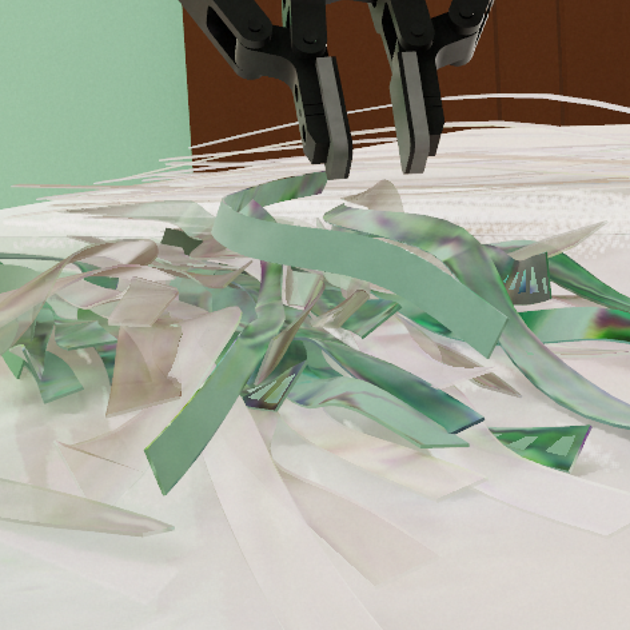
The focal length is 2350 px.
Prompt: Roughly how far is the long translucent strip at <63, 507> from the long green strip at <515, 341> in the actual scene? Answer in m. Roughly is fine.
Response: 0.15 meters

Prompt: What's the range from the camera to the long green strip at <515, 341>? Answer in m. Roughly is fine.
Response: 0.50 meters

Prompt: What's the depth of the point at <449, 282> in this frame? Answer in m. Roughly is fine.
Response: 0.48 meters

